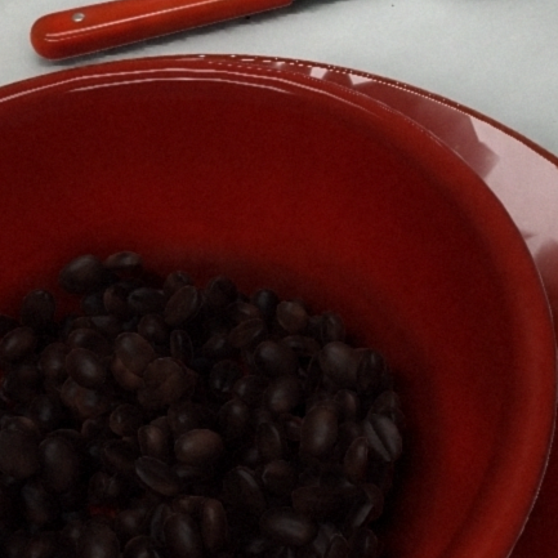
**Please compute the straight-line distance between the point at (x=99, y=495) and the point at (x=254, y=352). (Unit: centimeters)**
4.6 centimetres

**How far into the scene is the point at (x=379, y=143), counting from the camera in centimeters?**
21.9 centimetres

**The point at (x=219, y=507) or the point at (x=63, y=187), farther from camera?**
the point at (x=63, y=187)

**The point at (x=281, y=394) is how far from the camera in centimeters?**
22.2 centimetres

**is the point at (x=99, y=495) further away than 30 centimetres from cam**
no

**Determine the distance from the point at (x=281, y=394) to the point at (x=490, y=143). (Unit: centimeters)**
9.2 centimetres

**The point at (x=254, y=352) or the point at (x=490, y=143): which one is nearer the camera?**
the point at (x=254, y=352)

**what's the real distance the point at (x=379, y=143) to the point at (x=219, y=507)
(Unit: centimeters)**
8.4 centimetres

